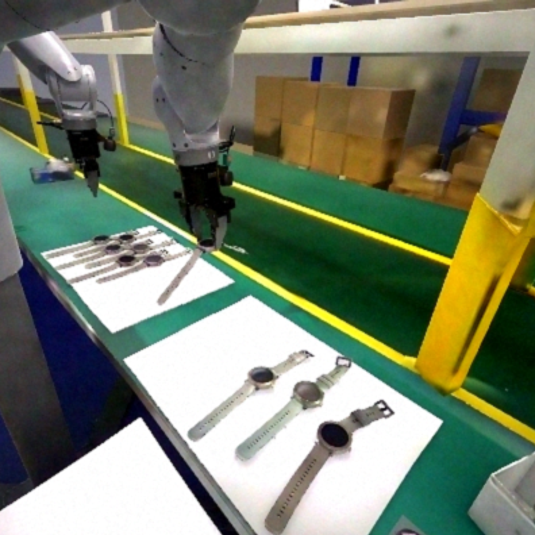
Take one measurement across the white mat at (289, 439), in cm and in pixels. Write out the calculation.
Physical span ≈ 42.4 cm
Endpoints: (148, 346), (387, 504)
Apparent span = √((387 - 148)² + (504 - 346)²) = 287 px
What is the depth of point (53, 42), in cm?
77.4
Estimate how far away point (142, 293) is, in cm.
80.0
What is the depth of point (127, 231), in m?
1.066
